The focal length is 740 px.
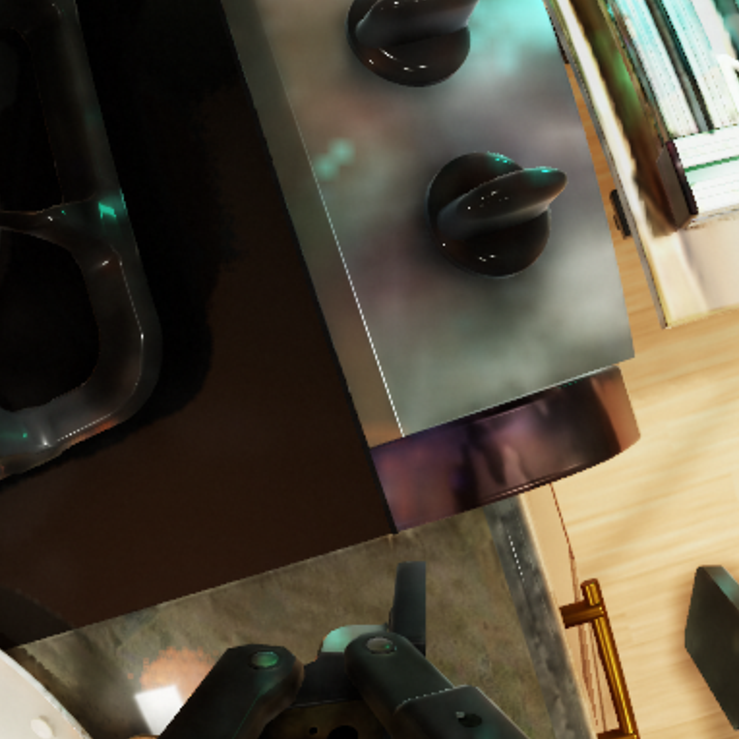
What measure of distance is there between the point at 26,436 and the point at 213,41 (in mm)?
154

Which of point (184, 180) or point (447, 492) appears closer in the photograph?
point (447, 492)

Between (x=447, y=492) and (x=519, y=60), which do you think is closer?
(x=447, y=492)

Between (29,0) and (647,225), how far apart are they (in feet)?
0.981

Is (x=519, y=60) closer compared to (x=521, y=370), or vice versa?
(x=521, y=370)

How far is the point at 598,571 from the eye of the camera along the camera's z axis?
3.595 ft

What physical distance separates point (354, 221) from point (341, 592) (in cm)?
12.4

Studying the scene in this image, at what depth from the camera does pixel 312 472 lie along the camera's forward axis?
0.244 metres

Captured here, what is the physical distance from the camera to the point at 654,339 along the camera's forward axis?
107.7cm

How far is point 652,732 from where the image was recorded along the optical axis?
1.070 metres

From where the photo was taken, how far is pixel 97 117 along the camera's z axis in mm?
242

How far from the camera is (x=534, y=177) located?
0.228m

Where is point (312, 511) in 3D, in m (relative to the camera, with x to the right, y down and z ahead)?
(-0.019, 0.047, 0.244)

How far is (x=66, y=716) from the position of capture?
24.4 centimetres

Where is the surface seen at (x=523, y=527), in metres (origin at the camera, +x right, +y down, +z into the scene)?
(0.050, 0.051, 0.234)

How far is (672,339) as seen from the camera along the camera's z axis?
42.14 inches

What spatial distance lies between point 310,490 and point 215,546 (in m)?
0.042
